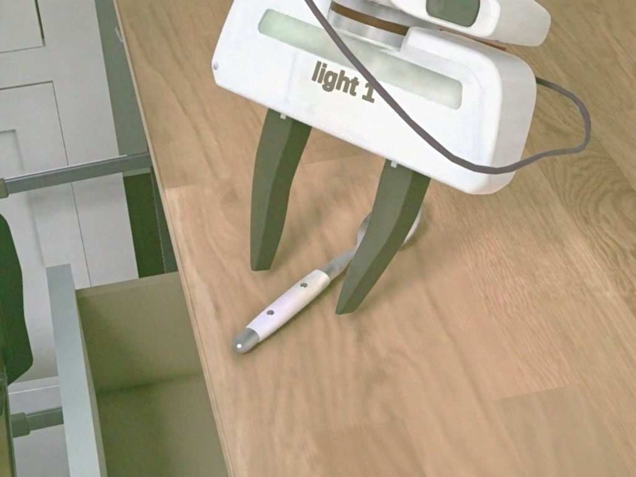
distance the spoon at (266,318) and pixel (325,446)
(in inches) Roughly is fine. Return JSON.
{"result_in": 4}

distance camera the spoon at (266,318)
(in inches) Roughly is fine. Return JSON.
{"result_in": 31}

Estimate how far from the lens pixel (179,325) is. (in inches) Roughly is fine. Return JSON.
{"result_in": 40}

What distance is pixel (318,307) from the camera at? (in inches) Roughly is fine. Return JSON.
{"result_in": 32}

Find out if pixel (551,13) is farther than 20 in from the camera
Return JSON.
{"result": true}

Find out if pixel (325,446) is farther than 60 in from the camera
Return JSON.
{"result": false}

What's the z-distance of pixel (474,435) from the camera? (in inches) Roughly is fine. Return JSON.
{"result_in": 28}

